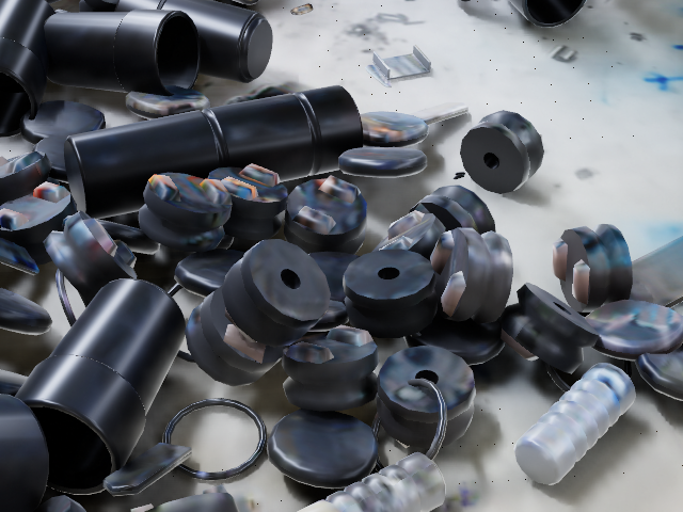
[request] Distance, the small fitting @ column 564, row 334 to the point at column 122, row 486?
A: 15.4 centimeters
B: 9.9 centimeters
[reply] B
[request] Tell me the distance from the camera to the small fitting @ column 564, row 334.
A: 36.7 centimeters
B: 25.1 centimeters
[reply] B
[request] How much distance separates the camera from the point at column 334, row 481?
A: 15.1 centimeters
B: 34.9 centimeters
C: 22.9 centimeters
[reply] C
